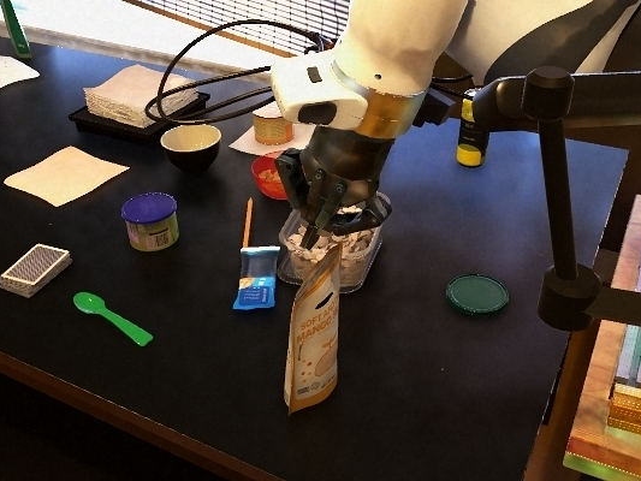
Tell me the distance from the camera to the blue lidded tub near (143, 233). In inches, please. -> about 43.2 inches
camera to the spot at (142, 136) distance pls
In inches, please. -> about 54.7 inches
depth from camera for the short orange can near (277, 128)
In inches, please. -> about 54.6 inches
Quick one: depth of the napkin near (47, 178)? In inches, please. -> about 51.8 inches
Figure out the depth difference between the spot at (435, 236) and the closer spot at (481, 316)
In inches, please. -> about 6.4 inches
